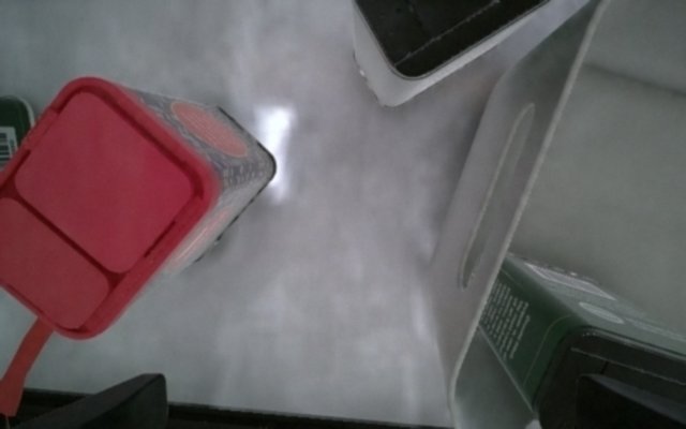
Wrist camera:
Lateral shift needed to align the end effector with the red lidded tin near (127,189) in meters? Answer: 0.061m to the left.
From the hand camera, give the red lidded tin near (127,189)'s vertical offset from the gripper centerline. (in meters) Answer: 0.042m up.
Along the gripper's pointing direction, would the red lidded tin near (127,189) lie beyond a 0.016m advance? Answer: Yes.
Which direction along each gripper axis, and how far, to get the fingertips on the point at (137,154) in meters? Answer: 0.057m to the left, 0.051m up, 0.026m forward.
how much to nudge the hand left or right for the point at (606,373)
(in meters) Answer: 0.062m to the right.
